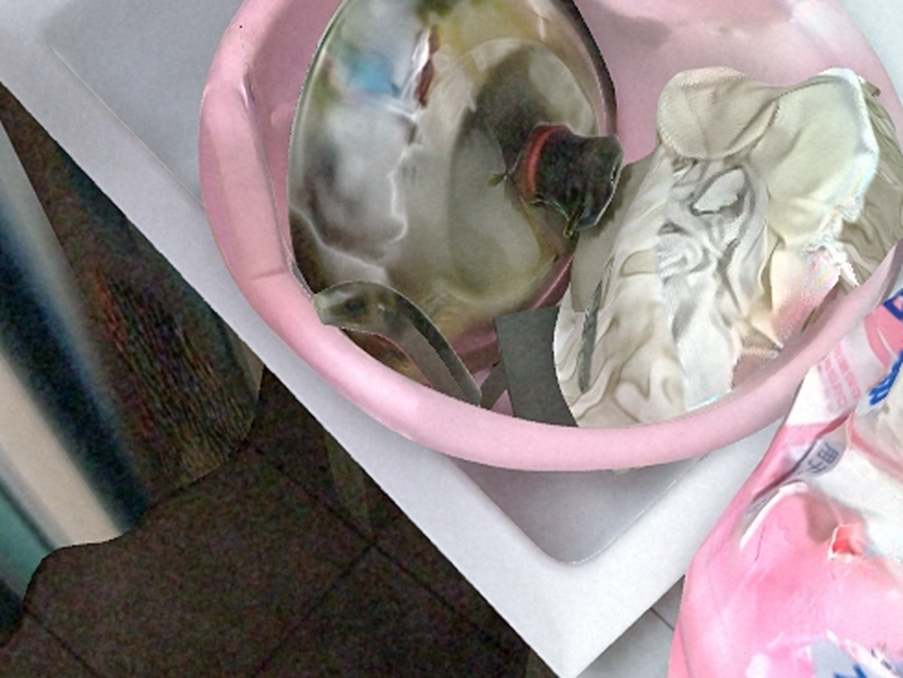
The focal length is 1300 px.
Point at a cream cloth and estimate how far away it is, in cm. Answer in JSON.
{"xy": [828, 202], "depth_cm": 60.0}
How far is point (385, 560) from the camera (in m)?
1.45
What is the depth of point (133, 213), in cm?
66.4
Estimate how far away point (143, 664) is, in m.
1.40
